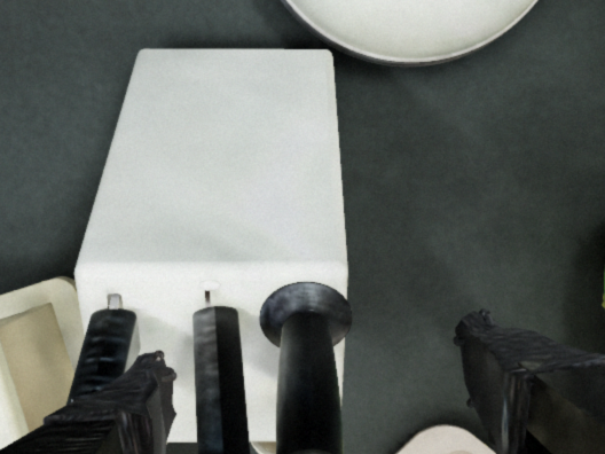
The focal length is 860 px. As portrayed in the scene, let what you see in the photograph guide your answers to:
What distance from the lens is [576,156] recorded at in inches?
13.97

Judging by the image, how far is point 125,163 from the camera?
0.847ft

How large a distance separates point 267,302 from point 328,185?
45 millimetres

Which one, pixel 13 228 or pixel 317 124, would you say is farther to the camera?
pixel 13 228

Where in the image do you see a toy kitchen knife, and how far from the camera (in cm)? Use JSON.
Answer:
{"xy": [213, 412], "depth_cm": 19.5}

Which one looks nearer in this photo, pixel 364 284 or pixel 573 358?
pixel 573 358

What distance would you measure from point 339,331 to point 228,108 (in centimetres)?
9.8

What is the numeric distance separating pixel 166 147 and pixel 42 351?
0.10 meters

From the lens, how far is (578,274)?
0.36 metres

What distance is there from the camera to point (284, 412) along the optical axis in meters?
0.19

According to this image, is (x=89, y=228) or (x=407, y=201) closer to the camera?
(x=89, y=228)

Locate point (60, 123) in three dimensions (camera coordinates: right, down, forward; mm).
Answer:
(-99, -42, 350)

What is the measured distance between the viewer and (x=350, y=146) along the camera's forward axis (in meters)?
0.35

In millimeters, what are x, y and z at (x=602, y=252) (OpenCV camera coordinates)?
(123, 11, 356)

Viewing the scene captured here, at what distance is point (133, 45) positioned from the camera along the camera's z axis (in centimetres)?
34.9

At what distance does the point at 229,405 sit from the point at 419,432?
0.548ft

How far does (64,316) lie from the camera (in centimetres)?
34.2

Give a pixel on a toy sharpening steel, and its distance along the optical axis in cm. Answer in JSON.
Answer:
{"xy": [285, 318], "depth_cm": 22.0}

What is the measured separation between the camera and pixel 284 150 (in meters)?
0.27
